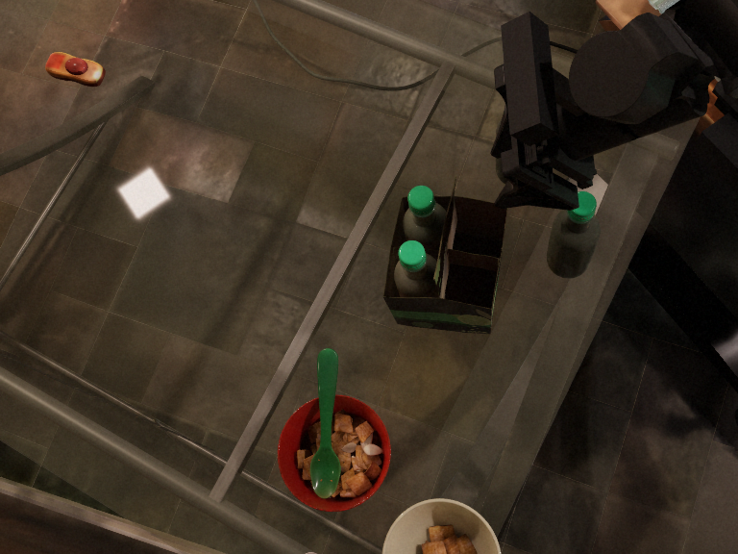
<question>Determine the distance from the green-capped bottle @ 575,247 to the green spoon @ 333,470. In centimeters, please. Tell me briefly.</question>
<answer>Roughly 34.2 cm.</answer>
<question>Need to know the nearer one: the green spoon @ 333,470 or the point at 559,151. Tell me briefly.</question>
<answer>Going with the point at 559,151.</answer>
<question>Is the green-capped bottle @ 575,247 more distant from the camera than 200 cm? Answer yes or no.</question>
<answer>no</answer>
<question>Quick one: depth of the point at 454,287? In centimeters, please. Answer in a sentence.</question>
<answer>It's roughly 96.3 cm from the lens.</answer>
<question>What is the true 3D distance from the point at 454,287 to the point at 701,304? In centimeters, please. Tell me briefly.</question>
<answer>About 73.8 cm.</answer>
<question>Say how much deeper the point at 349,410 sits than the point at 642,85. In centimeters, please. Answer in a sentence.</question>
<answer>That's about 37.1 cm.</answer>
